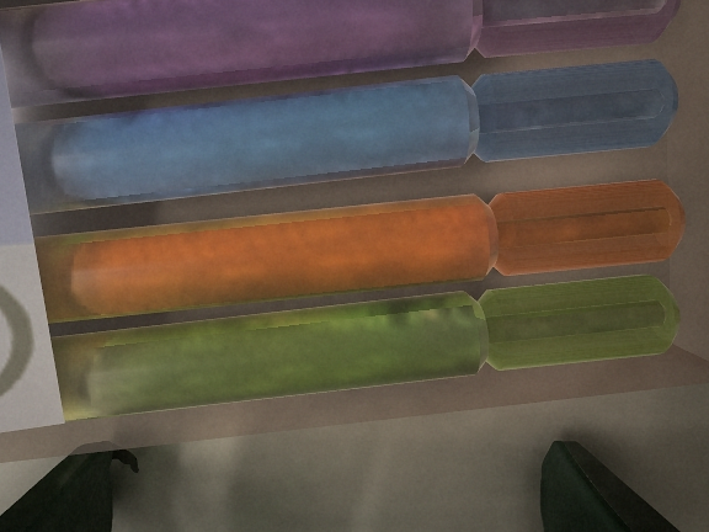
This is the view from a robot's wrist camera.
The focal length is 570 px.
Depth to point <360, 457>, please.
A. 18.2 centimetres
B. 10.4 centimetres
B
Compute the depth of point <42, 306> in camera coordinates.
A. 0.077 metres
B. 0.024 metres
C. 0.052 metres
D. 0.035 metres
A
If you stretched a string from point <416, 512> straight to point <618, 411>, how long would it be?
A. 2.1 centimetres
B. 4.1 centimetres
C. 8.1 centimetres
B
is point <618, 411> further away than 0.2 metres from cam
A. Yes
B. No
B
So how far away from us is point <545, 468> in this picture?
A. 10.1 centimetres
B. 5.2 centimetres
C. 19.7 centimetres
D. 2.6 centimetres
A
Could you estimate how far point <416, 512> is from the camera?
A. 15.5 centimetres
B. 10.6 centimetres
B
